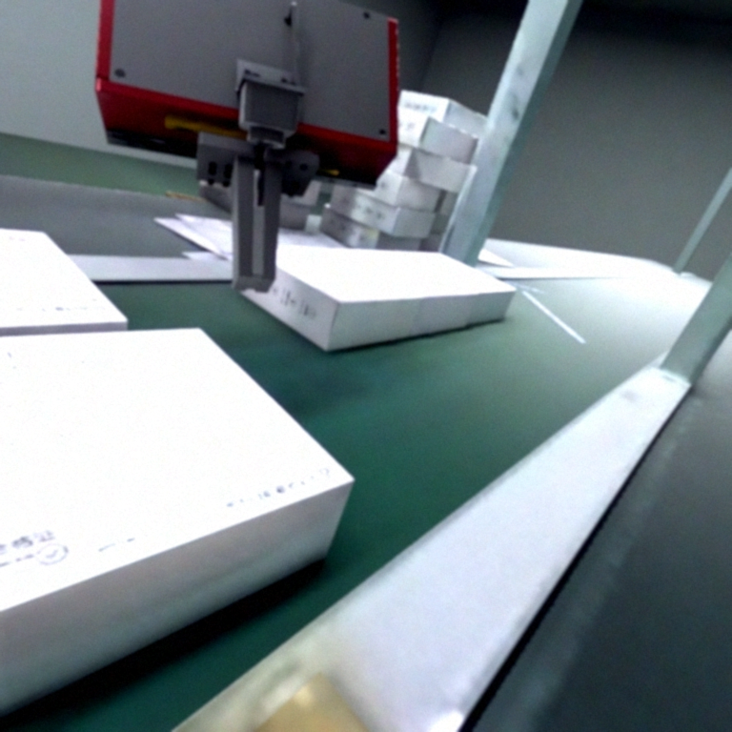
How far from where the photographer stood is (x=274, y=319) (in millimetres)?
422

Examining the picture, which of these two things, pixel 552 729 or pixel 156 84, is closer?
pixel 552 729

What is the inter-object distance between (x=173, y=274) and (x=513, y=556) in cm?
35.3

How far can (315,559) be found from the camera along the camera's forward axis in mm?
201

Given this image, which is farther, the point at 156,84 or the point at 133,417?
the point at 156,84

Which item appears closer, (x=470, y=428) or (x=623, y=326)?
(x=470, y=428)

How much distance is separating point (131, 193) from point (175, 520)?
25.64 inches

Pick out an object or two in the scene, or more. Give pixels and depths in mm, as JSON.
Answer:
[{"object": "small white box", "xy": [321, 290], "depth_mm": 391}]

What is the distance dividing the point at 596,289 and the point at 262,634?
1.285 m

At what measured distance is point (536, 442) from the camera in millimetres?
365

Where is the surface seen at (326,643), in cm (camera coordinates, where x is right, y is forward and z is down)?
(-1.3, 16.2, 9.2)

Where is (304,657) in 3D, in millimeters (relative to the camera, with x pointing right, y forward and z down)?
(-20, 155, 93)

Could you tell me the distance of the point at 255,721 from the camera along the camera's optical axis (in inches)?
5.32

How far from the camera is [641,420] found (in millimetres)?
446

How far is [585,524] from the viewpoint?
0.884 ft

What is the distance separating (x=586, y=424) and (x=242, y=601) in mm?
317

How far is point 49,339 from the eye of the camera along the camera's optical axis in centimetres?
21.1

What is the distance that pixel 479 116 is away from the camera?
86.7cm
